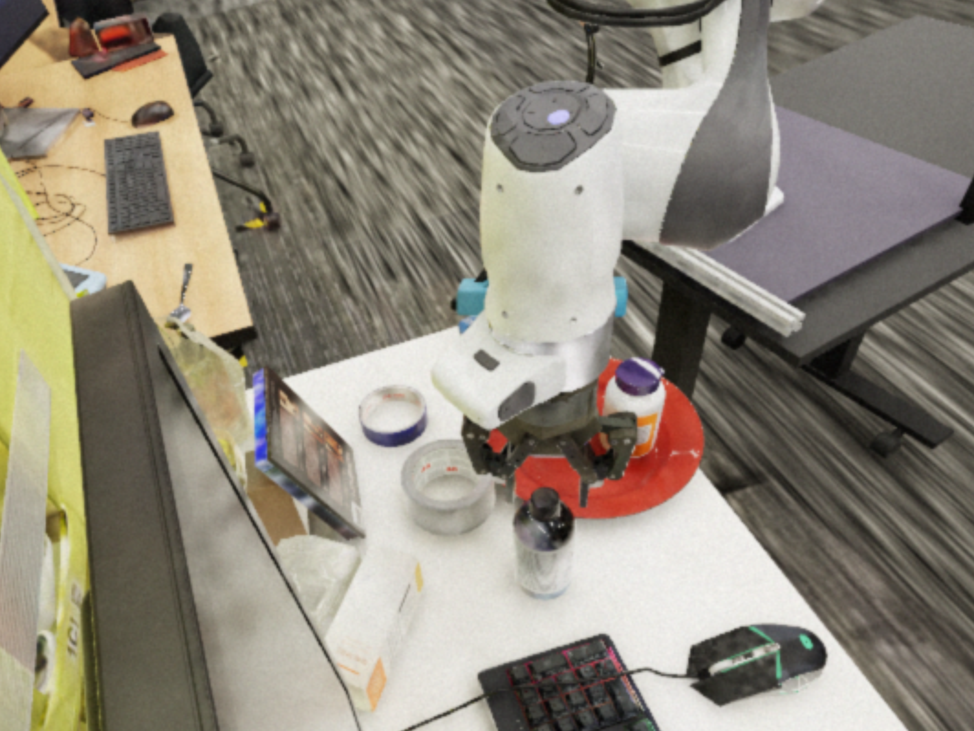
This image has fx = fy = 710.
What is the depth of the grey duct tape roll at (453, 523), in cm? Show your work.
Actual size ≈ 11.2 cm
Edge pixels: (447, 439), (447, 536)
Size in pixels = 536 − 439 = 97 px
Distance = focal length × actual size ÷ size in pixels = 710 × 11.2 ÷ 97 = 82.0 cm
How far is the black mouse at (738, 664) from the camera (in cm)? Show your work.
Actual size ≈ 11.8 cm
Edge pixels: (689, 674), (825, 649)
Size in pixels = √((825 − 689)² + (674 − 649)²) = 138 px
Distance = focal length × actual size ÷ size in pixels = 710 × 11.8 ÷ 138 = 60.7 cm
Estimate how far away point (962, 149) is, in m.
1.145
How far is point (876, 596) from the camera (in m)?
1.447
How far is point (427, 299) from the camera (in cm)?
229.2
